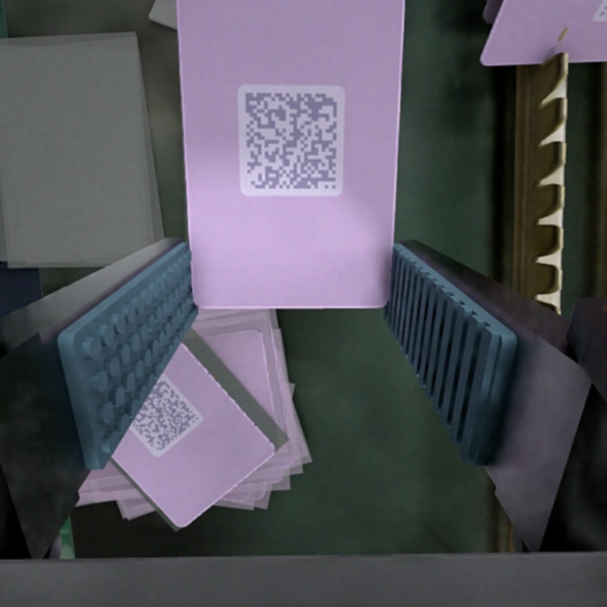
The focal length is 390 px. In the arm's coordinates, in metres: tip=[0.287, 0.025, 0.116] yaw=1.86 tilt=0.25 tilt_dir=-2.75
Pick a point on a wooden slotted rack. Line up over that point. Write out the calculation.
Wooden slotted rack: at (542, 119)
Where the gripper would land: (296, 273)
Error right in the image ≈ 0.087 m
Error up in the image ≈ 0.055 m
Image right, in the arm's axes = (cos(yaw), sin(yaw)) = (cos(1.86), sin(1.86)) = (-0.285, 0.958)
Image up, in the arm's axes = (-sin(yaw), cos(yaw)) = (-0.958, -0.285)
Move = error right × image right + error up × image up = 0.087 × (-0.285, 0.958) + 0.055 × (-0.958, -0.285) = (-0.077, 0.068) m
New position = tip + move = (0.287, 0.025) + (-0.077, 0.068) = (0.210, 0.093) m
Length of the move = √((-0.077)² + 0.068²) = 0.103 m
Lined up before moving (within 0.02 m)? 0.103 ≥ 0.02, so no
